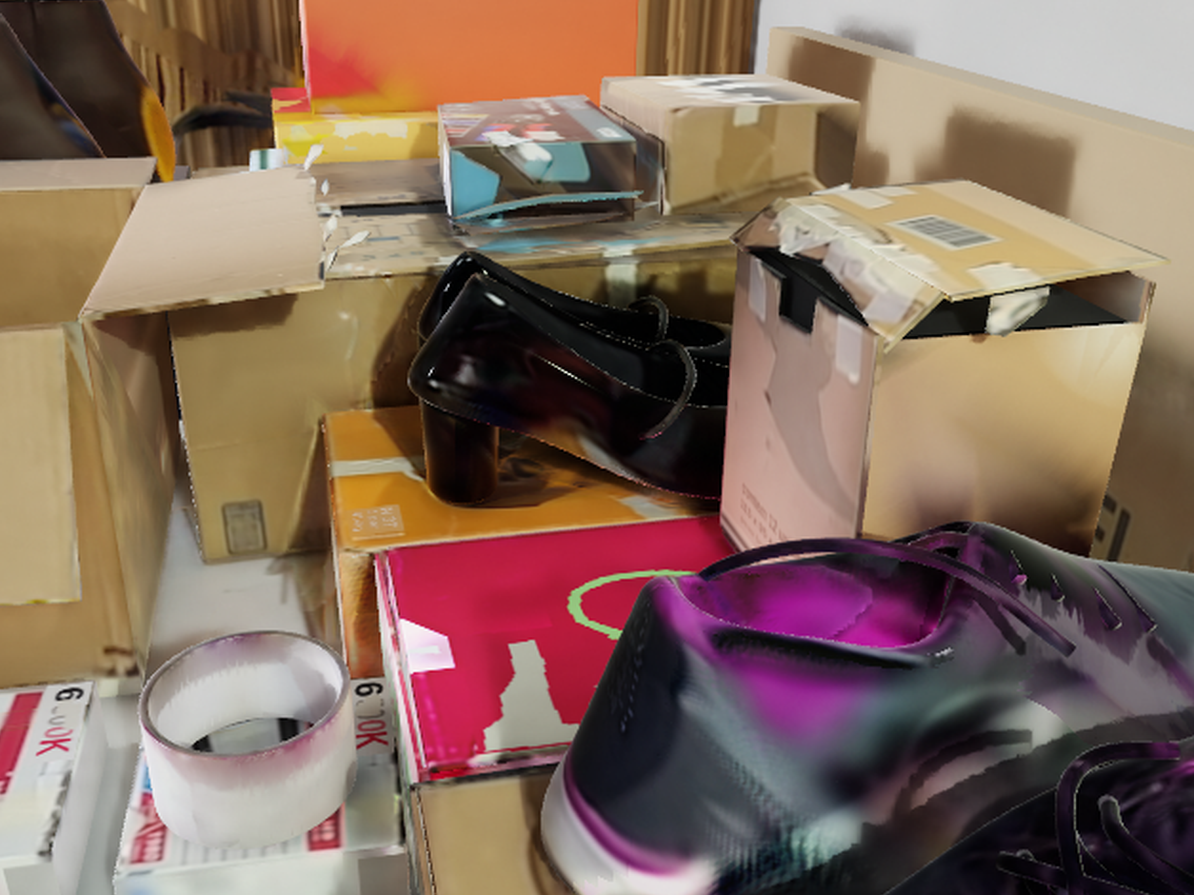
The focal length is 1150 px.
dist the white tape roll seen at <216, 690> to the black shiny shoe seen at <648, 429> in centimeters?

Around 22 cm.

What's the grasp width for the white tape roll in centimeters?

Roughly 8 cm.

